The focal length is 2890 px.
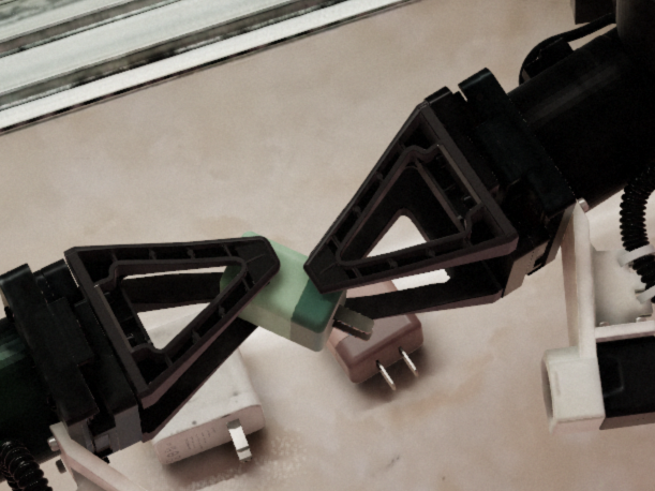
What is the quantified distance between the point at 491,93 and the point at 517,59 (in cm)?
32.6

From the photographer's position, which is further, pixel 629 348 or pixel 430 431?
pixel 430 431

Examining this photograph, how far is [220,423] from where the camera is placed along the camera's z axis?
4.434ft

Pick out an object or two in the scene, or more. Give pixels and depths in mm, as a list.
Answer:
- green plug [304, 306]: 1125 mm

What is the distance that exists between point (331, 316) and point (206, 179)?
0.32 meters

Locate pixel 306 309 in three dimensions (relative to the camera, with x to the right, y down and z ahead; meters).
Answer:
(-0.008, 0.025, 1.125)

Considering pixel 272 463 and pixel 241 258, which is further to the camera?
pixel 272 463

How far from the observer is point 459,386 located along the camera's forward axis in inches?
54.14

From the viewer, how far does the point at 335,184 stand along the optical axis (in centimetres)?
142.8

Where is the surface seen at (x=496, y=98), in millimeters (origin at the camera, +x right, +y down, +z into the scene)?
(66, -57, 1125)

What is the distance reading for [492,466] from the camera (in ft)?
4.45

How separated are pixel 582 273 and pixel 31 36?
1.474ft

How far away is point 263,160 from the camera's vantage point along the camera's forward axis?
1.44 metres

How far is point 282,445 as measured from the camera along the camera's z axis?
1371 millimetres

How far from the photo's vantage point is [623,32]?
1135 mm

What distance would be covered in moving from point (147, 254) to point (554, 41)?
0.19 m

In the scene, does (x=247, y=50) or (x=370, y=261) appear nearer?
(x=370, y=261)

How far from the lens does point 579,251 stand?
113.8 centimetres
